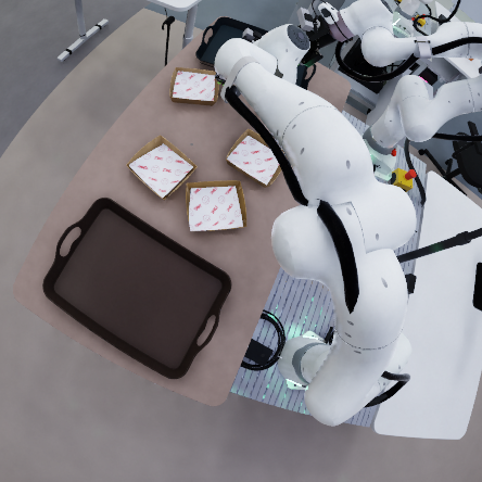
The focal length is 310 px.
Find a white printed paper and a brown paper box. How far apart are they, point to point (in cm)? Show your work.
White printed paper: at (218, 215), depth ≈ 77.4 cm
Brown paper box: at (192, 70), depth ≈ 84.9 cm
Offset across the image ≈ 47.4 cm
Depth offset = 84.9 - 77.4 = 7.5 cm
Total distance = sqrt(offset across the image^2 + depth offset^2) = sqrt(47.4^2 + 7.5^2) = 48.0 cm
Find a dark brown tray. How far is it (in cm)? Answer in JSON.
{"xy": [116, 256], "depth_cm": 65.0}
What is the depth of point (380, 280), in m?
0.38
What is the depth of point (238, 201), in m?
0.78
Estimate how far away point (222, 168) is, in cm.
82.0
